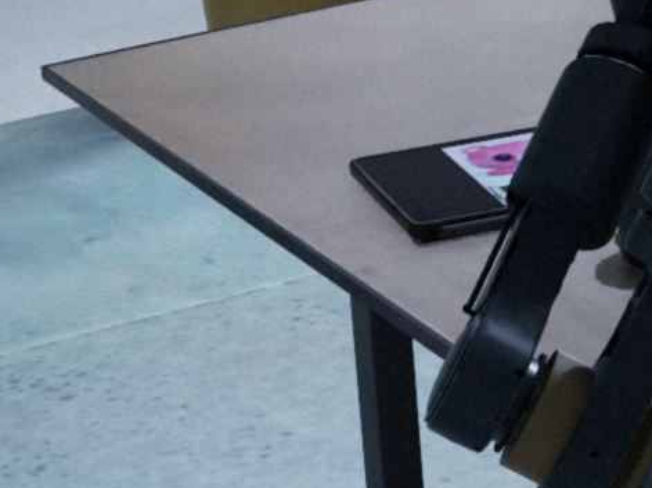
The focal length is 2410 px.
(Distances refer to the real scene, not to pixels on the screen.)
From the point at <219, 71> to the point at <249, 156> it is 0.25 m.
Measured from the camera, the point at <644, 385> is 1.19 m away.
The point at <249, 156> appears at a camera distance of 1.95 m.
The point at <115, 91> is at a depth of 2.15 m.
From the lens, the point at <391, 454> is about 2.40 m away.
